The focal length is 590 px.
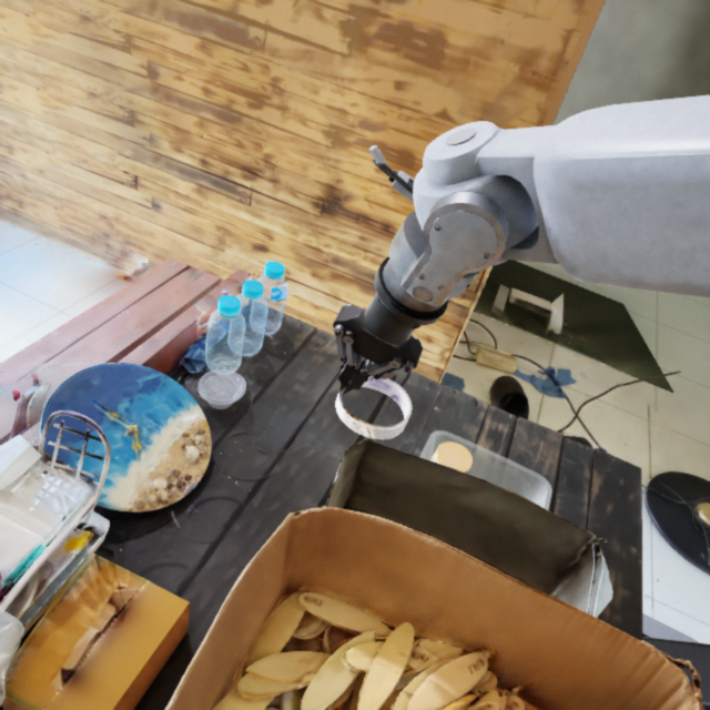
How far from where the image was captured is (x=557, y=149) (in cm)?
34.8

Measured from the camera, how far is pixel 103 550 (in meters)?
0.66

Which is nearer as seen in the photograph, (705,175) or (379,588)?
(705,175)

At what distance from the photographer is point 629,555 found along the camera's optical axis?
0.81m

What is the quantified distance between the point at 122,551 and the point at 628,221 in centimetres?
60.4

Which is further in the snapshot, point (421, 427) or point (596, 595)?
point (421, 427)

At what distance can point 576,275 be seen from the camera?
39.3 centimetres

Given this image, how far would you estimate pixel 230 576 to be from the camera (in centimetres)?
66.6

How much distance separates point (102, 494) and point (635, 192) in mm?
604

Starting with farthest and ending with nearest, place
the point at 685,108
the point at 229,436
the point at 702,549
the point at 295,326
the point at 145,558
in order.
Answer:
the point at 702,549
the point at 295,326
the point at 229,436
the point at 145,558
the point at 685,108

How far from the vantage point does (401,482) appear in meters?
0.73

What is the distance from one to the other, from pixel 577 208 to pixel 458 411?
2.101ft

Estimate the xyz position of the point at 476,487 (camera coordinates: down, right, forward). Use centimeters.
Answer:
(15.6, 14.3, 69.5)

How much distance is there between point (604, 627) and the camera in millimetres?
502

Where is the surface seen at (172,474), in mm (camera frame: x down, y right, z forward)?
(145, -222, 722)

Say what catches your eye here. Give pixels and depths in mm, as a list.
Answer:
- tape ring [371,430]: 639 mm
- yellow-orange box [95,616]: 545 mm

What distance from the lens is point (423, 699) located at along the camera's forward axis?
1.737ft

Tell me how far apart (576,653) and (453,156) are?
0.44 m
